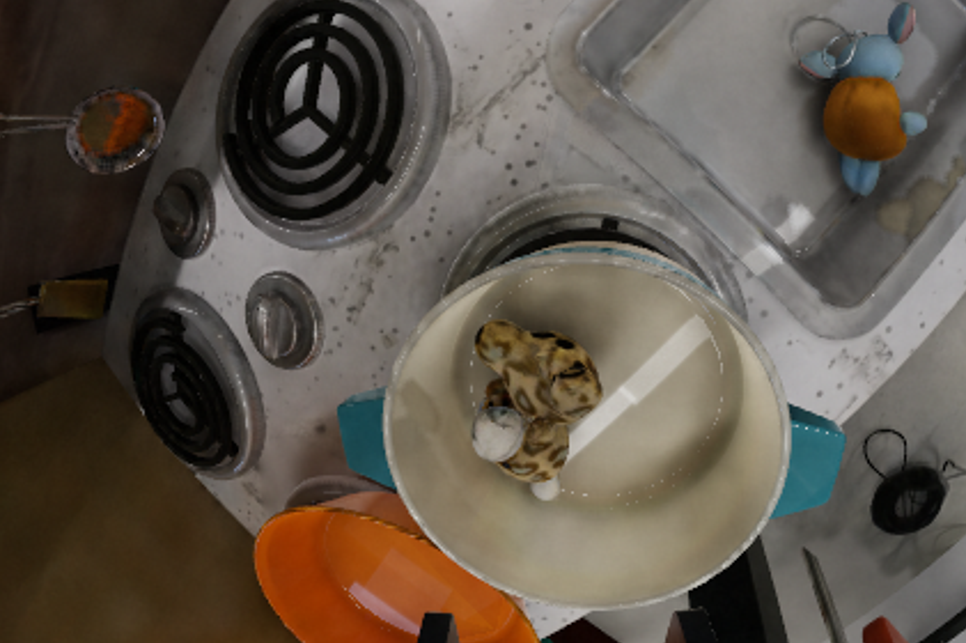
how should u move the fingers to reach the hanging spatula (side, height, depth)
(A) right by 23.6 centimeters; up by 6.3 centimeters; forward by 9.6 centimeters (B) right by 23.6 centimeters; down by 6.3 centimeters; forward by 9.6 centimeters (C) left by 23.6 centimeters; up by 6.3 centimeters; forward by 9.6 centimeters (D) left by 23.6 centimeters; down by 6.3 centimeters; forward by 9.6 centimeters

(C) left by 23.6 centimeters; up by 6.3 centimeters; forward by 9.6 centimeters

In the gripper frame, how far must I translate up or down so I'm aligned with the beige spotted toy @ (512,425)? Give it in centimetres.

up by 1.8 centimeters

Need to align with the spot at (88,37): what's my horizontal and vertical correction?
(A) left by 21.6 centimeters; up by 18.9 centimeters (B) left by 21.6 centimeters; down by 18.9 centimeters (C) right by 21.6 centimeters; down by 18.9 centimeters (D) right by 21.6 centimeters; up by 18.9 centimeters

(A) left by 21.6 centimeters; up by 18.9 centimeters

